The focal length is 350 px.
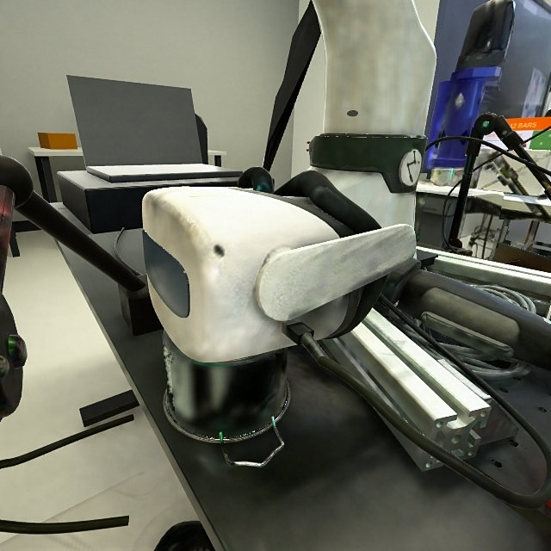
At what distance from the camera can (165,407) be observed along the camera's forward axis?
0.836 ft

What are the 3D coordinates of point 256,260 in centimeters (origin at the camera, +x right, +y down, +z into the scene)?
(-0.9, -0.7, 16.1)

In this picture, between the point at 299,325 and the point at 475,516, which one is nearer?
the point at 299,325

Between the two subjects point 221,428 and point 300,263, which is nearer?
point 300,263

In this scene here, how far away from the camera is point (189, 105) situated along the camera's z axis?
1050mm

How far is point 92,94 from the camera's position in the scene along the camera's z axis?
897 millimetres

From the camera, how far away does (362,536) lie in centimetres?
17.8

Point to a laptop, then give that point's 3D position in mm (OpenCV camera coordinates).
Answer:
[159,121], at (-333, -442, 1001)

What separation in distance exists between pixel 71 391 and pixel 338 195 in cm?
142.2

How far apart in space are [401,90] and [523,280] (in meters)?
0.25

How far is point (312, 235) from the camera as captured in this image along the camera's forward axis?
0.583ft

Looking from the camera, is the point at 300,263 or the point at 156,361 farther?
the point at 156,361

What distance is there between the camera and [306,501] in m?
0.20

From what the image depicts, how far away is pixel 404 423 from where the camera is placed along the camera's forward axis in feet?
0.41

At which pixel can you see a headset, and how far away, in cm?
(281,291), 16.3 cm

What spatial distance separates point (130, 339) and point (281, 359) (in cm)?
17.9

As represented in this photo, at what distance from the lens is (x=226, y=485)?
7.95 inches

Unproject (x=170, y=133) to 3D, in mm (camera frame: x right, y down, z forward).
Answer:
(-307, -418, 1021)

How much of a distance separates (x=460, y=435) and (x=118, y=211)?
69.2cm
